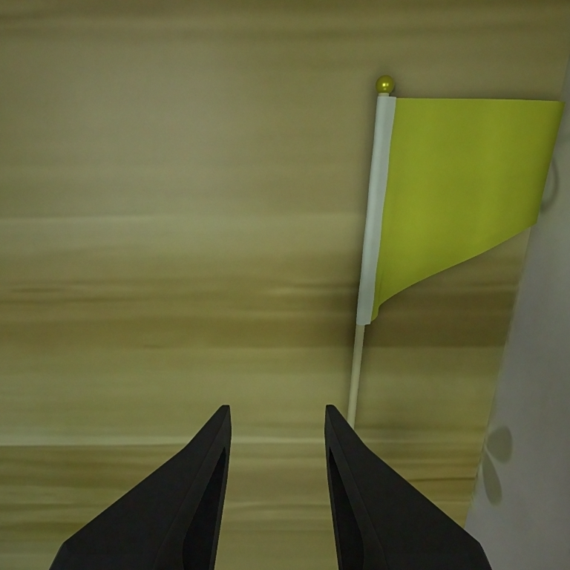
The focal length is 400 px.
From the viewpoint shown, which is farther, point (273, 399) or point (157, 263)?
point (273, 399)

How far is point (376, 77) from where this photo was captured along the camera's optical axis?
0.209 meters

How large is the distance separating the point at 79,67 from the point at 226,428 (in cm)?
19.8

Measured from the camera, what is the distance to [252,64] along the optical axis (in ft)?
0.678

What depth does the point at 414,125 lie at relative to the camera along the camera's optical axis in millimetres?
214

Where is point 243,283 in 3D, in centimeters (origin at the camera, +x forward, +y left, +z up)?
(25.1, 2.6, 0.1)

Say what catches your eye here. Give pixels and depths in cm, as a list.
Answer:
- yellow flag (482, 157): 21.8 cm

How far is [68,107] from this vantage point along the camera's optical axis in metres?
0.215

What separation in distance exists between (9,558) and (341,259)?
387 mm

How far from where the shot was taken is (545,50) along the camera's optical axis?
204 mm

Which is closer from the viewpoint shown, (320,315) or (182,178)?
(182,178)

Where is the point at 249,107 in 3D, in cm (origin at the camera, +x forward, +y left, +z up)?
(21.4, 1.9, 9.6)

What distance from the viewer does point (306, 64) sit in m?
0.207

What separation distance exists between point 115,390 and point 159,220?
130 millimetres

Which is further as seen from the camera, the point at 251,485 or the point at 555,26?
the point at 251,485

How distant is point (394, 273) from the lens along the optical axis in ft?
0.804

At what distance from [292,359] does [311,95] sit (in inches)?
6.45

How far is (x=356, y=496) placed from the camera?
94mm
